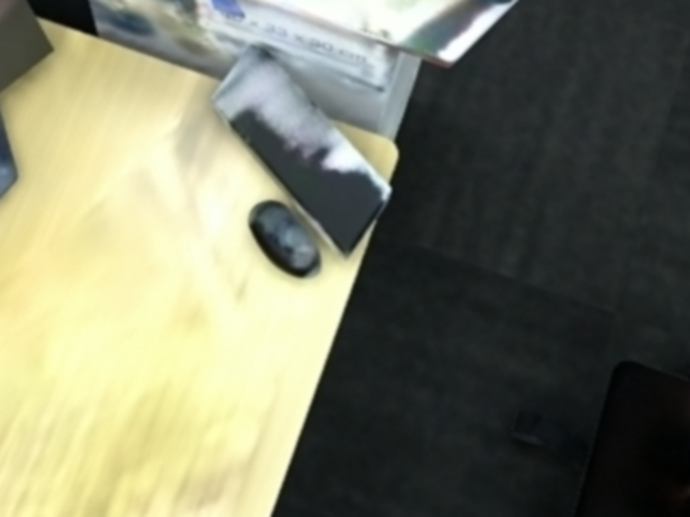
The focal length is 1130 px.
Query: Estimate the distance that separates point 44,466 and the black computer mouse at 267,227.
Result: ~1.1ft
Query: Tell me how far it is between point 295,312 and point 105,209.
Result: Around 0.8ft.
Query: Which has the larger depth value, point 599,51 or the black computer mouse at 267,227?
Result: Point 599,51 is further away.
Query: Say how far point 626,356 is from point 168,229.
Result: Roughly 3.5ft in a straight line.
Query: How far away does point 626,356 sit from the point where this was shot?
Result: Roughly 6.8ft.
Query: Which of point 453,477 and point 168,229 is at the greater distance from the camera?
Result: Point 453,477 is further away.
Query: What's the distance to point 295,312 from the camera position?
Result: 4.2ft or so.
